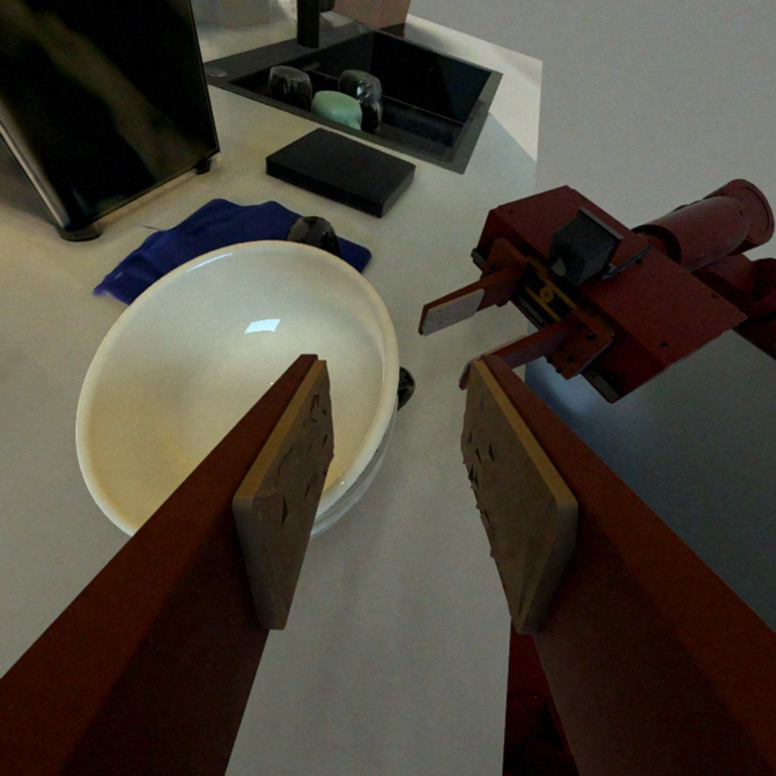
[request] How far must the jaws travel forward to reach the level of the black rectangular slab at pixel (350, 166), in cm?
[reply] 38.5 centimeters
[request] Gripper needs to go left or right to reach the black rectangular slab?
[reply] Left
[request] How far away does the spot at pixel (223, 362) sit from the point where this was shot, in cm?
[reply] 15.0 centimeters
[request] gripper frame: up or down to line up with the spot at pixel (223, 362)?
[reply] Down
